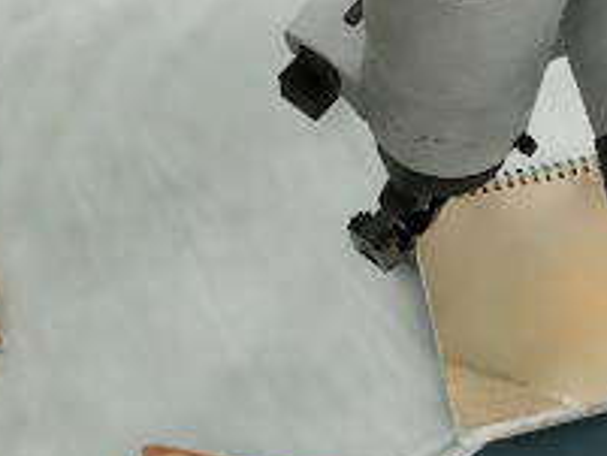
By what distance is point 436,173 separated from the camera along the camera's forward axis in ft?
2.142

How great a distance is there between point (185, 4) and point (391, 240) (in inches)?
10.42

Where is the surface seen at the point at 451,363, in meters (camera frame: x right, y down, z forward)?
(0.089, 0.082, 0.790)

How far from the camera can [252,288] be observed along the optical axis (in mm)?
819

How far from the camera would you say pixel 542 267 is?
808 millimetres

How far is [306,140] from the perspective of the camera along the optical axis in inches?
33.50

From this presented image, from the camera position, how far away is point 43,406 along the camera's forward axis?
0.798 meters

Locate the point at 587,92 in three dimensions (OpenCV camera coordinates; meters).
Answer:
(0.123, -0.059, 0.558)

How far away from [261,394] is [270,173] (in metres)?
0.143

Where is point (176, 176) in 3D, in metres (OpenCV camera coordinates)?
(-0.082, -0.033, 0.844)

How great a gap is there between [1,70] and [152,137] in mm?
114

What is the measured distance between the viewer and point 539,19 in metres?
0.526

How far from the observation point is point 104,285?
2.700 ft

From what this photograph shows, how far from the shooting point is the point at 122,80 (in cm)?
86.8

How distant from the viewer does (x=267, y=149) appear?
0.849m
